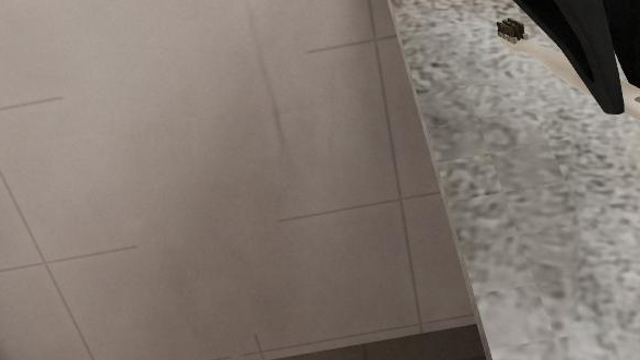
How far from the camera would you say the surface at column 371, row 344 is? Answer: 58 inches
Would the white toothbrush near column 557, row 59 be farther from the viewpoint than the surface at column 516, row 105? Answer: no
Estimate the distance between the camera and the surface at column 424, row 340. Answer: 57 inches
